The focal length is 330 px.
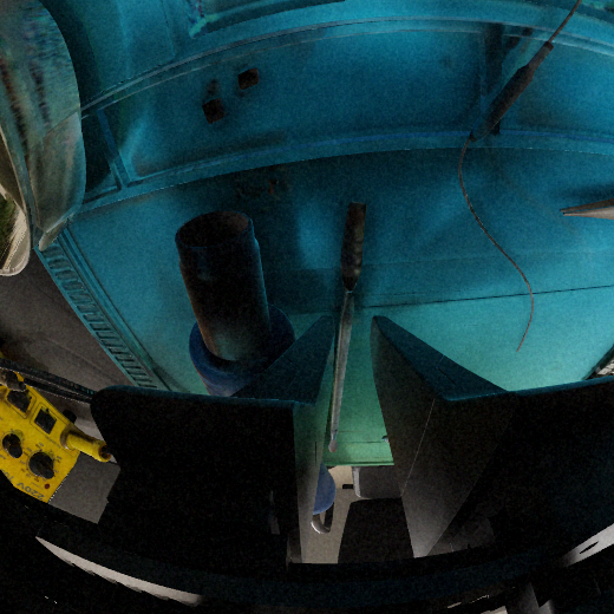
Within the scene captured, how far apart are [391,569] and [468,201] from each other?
87 mm

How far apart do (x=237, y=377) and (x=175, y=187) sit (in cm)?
5.9

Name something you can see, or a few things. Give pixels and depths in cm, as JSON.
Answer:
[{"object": "metal spudger", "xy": [354, 219], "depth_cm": 8.7}]

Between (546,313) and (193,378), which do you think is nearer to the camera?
(546,313)

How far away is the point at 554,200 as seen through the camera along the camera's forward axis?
0.076 m

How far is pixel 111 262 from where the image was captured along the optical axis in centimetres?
11.3

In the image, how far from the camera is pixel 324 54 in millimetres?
61

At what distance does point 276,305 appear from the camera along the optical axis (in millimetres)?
119

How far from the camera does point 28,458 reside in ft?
0.620

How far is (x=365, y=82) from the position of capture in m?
0.064

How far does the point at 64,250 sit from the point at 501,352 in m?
0.189

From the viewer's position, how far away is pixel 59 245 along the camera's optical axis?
108 mm

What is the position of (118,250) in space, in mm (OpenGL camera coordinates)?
(-71, 20, -109)

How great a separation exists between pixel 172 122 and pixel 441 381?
0.092m

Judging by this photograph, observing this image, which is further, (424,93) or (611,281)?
(611,281)

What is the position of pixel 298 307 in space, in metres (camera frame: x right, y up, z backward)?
(-0.003, 0.000, -0.119)

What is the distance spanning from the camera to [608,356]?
117 mm
